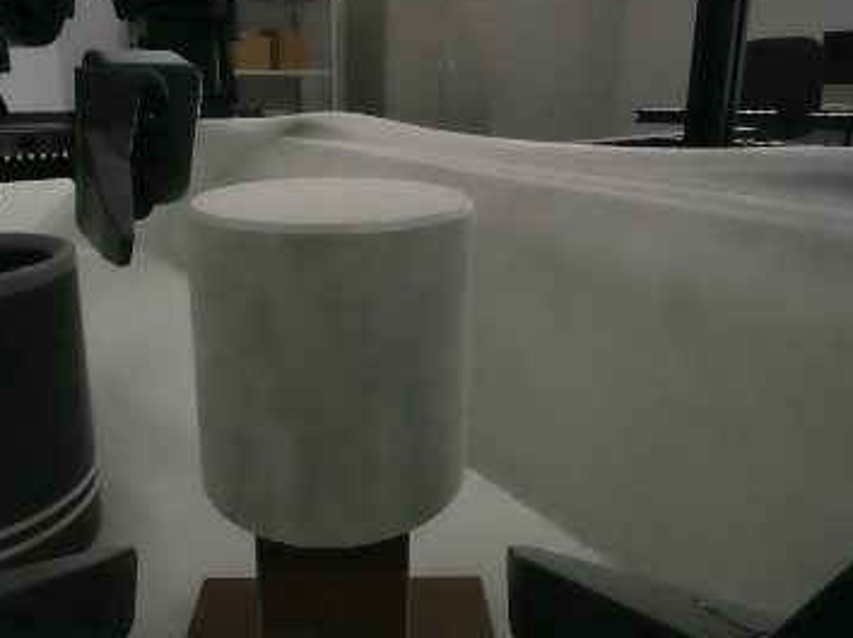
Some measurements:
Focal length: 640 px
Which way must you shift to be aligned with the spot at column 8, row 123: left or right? Left.
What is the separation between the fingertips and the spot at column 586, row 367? Around 105 mm.
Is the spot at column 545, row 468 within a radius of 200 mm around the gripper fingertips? Yes.
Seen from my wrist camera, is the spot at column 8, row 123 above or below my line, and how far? Up 107 mm.
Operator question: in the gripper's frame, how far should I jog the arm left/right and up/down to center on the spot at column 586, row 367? Right 67 mm, up 28 mm.
